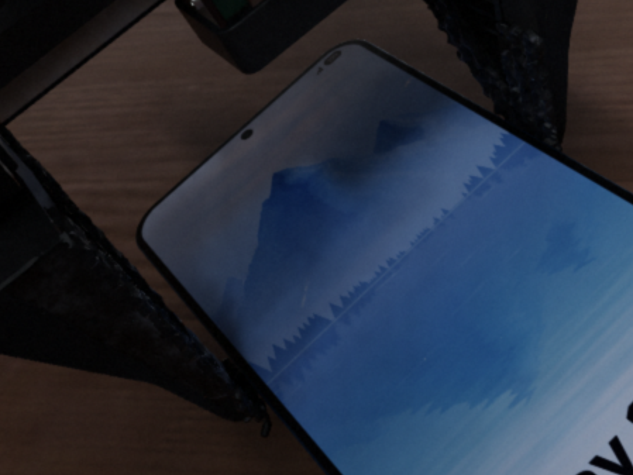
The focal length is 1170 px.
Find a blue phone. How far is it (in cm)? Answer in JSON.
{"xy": [341, 257], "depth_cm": 24.1}
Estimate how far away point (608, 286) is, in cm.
20.3
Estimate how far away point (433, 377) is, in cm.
20.8
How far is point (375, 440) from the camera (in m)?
0.205
